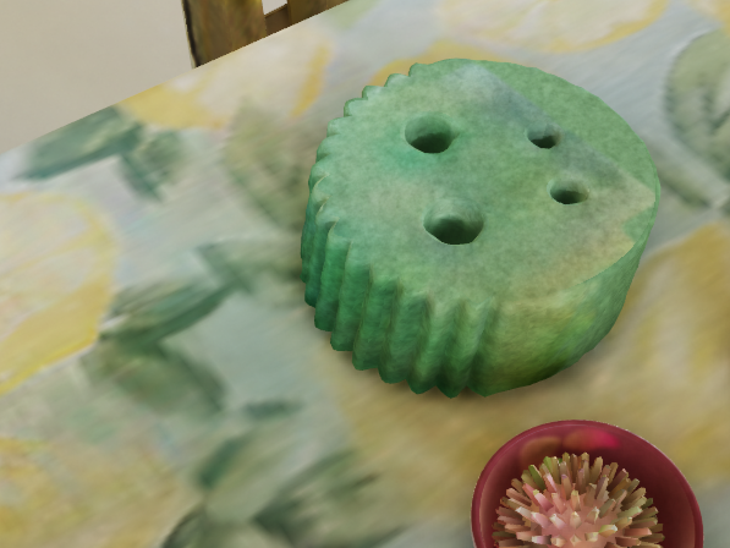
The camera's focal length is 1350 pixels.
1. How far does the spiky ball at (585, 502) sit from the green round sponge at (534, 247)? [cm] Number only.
7.4
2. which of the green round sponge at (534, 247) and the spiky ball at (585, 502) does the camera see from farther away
green round sponge
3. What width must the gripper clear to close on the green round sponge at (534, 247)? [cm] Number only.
9.1
